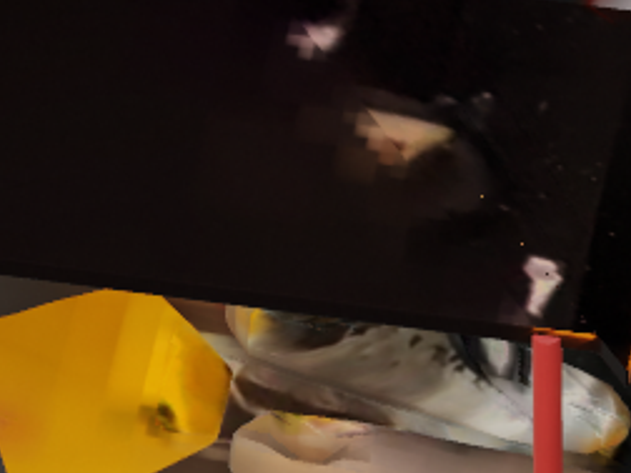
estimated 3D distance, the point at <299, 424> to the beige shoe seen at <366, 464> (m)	0.07
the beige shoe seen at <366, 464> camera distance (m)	4.31
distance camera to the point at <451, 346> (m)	4.43
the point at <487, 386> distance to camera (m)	4.42
